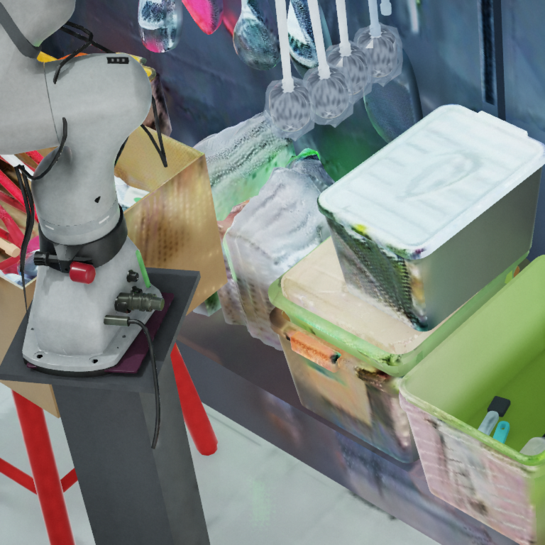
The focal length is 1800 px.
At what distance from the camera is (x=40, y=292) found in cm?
244.8

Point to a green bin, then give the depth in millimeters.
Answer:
(509, 499), 2845 millimeters

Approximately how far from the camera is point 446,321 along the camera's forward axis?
294.5 centimetres

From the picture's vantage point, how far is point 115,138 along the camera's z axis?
2.325 m

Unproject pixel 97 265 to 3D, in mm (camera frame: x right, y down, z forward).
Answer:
(-236, -9, 2430)

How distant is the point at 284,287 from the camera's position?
301.1 centimetres

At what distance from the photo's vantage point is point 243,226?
316.4 cm

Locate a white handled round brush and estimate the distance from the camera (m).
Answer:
(328, 106), 2.923 m

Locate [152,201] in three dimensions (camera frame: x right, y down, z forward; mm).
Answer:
(-185, -111, 2796)

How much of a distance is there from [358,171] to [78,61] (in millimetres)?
720

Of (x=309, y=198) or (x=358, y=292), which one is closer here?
(x=358, y=292)

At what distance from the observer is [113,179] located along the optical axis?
2407 millimetres

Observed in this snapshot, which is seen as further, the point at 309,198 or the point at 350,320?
the point at 309,198

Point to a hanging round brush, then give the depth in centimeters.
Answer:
(386,48), 298.2 centimeters

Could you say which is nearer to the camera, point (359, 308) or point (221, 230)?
point (359, 308)

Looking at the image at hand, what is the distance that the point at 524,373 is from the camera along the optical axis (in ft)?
10.268

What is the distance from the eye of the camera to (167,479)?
8.746 feet

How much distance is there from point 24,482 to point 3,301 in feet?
1.641

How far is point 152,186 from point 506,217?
0.590 metres

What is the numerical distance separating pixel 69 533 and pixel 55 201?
918 mm
